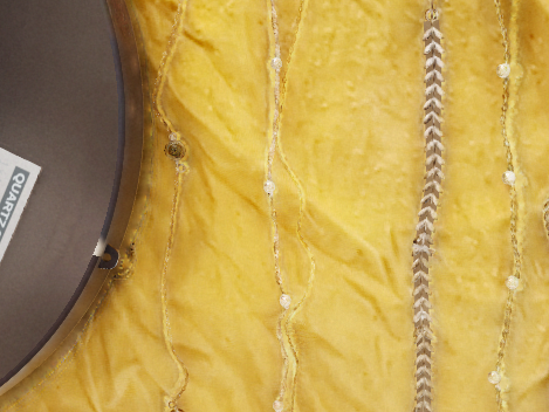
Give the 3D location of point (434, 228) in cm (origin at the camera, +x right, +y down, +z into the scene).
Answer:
(4.9, 0.7, 23.5)

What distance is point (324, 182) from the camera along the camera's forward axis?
23.5cm

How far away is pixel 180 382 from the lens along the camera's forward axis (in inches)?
9.27

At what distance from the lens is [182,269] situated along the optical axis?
229 millimetres

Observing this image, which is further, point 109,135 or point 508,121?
point 508,121

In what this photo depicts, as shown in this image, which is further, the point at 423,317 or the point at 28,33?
the point at 423,317

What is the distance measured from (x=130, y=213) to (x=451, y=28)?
111 millimetres

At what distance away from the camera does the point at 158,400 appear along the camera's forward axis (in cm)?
24.1

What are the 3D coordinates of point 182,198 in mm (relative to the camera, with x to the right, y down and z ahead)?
(-28, -2, 232)

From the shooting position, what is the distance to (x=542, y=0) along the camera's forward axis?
222mm

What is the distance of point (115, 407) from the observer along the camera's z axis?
0.240 metres

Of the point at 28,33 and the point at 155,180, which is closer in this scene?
the point at 28,33

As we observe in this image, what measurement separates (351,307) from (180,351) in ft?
0.182

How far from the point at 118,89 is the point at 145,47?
22 millimetres

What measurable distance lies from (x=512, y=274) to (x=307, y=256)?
0.065 metres

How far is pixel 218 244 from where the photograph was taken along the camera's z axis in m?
0.228

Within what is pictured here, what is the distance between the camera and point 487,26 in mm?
230
